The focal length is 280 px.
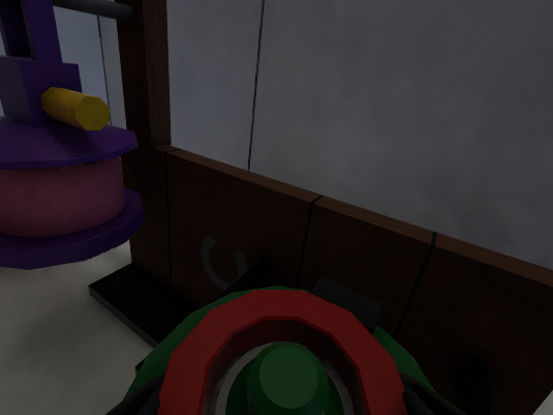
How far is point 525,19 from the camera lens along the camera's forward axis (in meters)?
0.225

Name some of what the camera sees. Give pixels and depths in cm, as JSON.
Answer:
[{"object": "cover", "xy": [24, 42], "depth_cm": 15.6}, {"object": "pin", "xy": [84, 118], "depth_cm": 13.6}, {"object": "purple disc", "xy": [51, 247], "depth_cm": 15.7}]

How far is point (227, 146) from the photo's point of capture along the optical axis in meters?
0.446

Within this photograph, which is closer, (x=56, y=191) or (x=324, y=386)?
(x=324, y=386)

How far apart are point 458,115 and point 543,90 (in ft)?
0.194

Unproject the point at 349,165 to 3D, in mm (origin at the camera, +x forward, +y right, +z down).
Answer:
(345, 89, -53)

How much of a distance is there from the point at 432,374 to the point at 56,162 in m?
0.229

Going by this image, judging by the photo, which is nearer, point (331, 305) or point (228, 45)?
point (331, 305)

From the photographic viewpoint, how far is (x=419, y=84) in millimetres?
279

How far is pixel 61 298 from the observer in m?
0.263

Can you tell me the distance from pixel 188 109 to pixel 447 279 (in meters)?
0.453

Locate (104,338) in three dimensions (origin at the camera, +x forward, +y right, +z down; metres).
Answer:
(0.234, -0.143, 0.108)

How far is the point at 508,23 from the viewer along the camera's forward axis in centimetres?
23.1

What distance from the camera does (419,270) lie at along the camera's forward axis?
0.471 feet

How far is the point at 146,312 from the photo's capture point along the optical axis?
247 mm

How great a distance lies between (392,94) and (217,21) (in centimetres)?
26.7

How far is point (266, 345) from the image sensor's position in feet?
0.306

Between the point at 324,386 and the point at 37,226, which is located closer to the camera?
the point at 324,386
